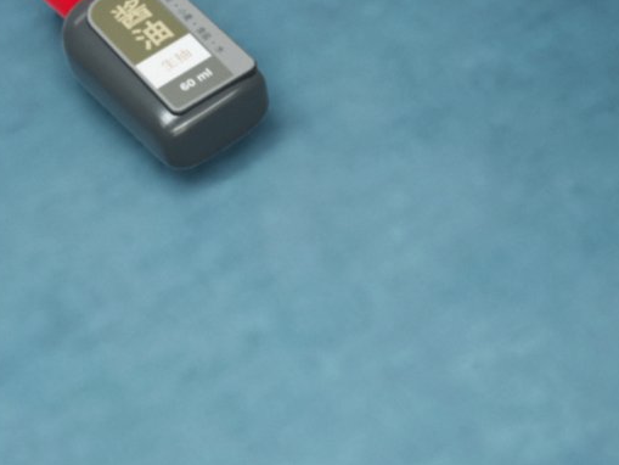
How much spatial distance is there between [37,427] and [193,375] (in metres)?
0.056

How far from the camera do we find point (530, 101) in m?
0.972

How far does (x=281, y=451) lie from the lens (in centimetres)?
89.1

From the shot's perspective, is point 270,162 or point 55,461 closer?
point 55,461

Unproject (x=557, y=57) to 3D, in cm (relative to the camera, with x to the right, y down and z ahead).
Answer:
(9.1, -6.4, 98.3)

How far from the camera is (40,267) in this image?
3.124 feet

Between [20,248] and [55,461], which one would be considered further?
[20,248]

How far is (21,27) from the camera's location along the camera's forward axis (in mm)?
1027

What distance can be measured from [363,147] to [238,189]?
0.156 ft

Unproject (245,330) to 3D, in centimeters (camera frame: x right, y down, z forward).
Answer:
(-2.2, 3.4, 92.4)

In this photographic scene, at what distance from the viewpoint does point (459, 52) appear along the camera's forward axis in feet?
3.250

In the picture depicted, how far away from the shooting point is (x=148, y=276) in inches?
37.14

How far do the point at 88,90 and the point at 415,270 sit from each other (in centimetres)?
15.5

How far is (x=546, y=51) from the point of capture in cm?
98.6

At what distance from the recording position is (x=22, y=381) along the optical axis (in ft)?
3.024

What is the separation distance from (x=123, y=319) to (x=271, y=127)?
9.8 cm
